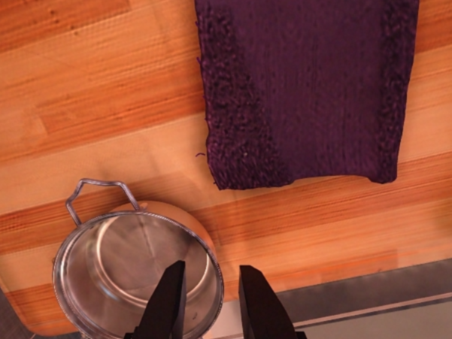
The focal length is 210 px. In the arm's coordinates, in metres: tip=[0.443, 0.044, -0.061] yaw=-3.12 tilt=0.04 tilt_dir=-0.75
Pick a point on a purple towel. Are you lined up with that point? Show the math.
Purple towel: pixel (277, 52)
Spot straight below the gripper: (214, 256)
Gap right in the picture ≈ 0.032 m
Gap up in the picture ≈ 0.123 m
Picture right, in the arm's axes = (cos(yaw), sin(yaw)) = (cos(-3.12), sin(-3.12)) = (-1.000, -0.022)
Picture up, in the arm's axes = (-sin(yaw), cos(yaw)) = (0.022, -1.000)
Move = gap right * picture right + gap up * picture up = 0.032 * (-1.000, -0.022) + 0.123 * (0.022, -1.000) = (-0.029, -0.124) m
Goal = tip + move = (0.443, 0.044) + (-0.029, -0.124) = (0.414, -0.080) m
Distance to move = sqrt((-0.029)^2 + (-0.124)^2) = 0.127 m
Lined up (within 0.02 m)? 0.127 >= 0.02, so no
